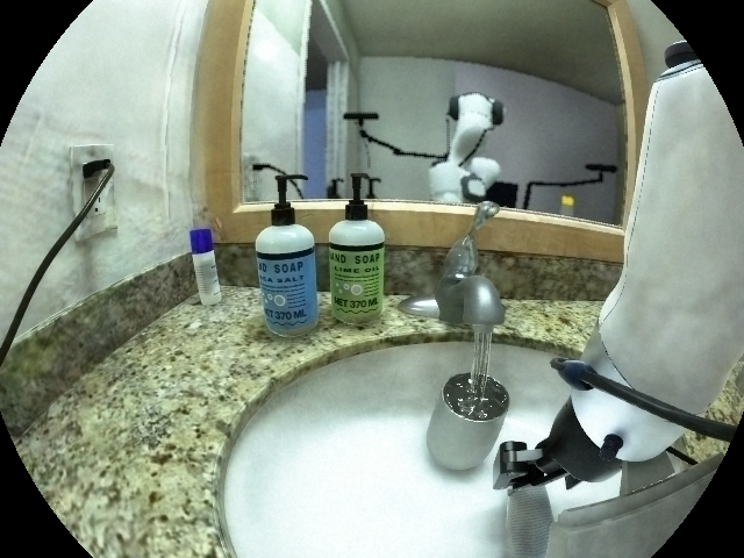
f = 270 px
- Before I do anything, I need to know how wide the green soap pump bottle at pixel column 352, row 295 is. I need it in inches.
- The green soap pump bottle at pixel column 352, row 295: about 2.5 inches.
- how long is the green soap pump bottle at pixel column 352, row 295 actually, not in the image
I need it in inches.
- It's 4.9 inches long.
- What's the straight distance from the green soap pump bottle at pixel column 352, row 295 over to the tap handle at pixel column 462, row 251 in inches?
- roughly 5.8 inches
